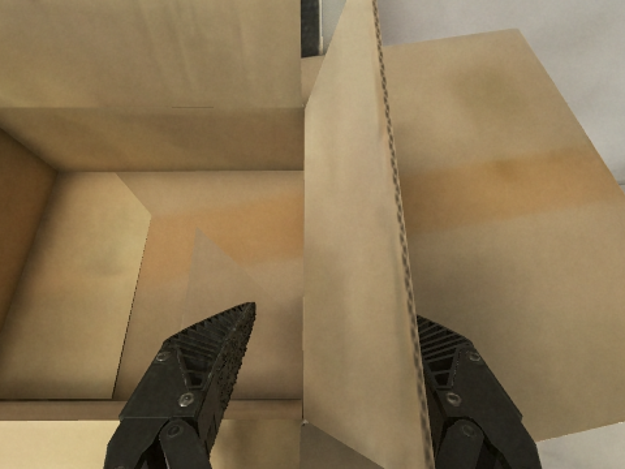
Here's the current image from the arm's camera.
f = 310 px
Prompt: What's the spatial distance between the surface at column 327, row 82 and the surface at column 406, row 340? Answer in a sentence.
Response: The distance separating the surface at column 327, row 82 and the surface at column 406, row 340 is roughly 15 cm.

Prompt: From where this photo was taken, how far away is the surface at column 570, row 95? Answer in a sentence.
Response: Along the camera's viewing axis, the surface at column 570, row 95 is 72 cm out.

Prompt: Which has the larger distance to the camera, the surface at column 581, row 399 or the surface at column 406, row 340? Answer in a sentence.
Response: Comparing the surface at column 406, row 340 and the surface at column 581, row 399, the more distant object is the surface at column 581, row 399.

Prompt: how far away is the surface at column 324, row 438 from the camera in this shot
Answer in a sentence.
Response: The camera sees the surface at column 324, row 438 at a depth of 22 cm.

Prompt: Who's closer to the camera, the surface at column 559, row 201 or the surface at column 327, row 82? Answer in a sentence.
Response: The nearer to the camera, of the surface at column 559, row 201 and the surface at column 327, row 82, is the surface at column 327, row 82.

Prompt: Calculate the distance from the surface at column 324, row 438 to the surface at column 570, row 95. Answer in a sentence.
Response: Measured in 3D, the distance from the surface at column 324, row 438 to the surface at column 570, row 95 is 90 cm.

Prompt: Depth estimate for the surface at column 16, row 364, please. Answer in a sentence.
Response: The surface at column 16, row 364 lies at roughly 23 cm from the camera.

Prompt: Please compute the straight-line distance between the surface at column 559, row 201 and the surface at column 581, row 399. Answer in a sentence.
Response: The straight-line distance between the surface at column 559, row 201 and the surface at column 581, row 399 is 16 cm.

